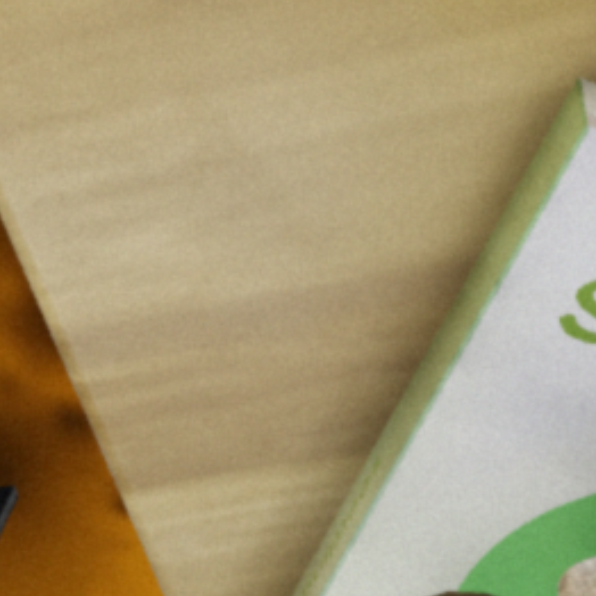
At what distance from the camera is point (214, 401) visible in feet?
0.649

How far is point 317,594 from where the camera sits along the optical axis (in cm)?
19.8

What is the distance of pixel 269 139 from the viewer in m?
0.177

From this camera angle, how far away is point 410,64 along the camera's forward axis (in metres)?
0.171

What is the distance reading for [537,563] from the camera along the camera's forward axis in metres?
0.190

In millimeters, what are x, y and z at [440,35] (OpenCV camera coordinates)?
(16, -29, 168)

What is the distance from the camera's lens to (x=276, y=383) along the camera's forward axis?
0.195 metres

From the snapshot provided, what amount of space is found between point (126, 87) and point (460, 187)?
4.0 cm

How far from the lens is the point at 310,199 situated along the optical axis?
0.181m

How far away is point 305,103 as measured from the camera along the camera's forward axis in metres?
0.175

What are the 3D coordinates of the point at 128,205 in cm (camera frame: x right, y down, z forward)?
(-2.0, -1.1, 18.4)

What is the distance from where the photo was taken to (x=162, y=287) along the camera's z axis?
0.622 feet

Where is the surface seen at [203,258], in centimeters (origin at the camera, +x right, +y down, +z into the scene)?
(-1.1, -0.5, 18.7)
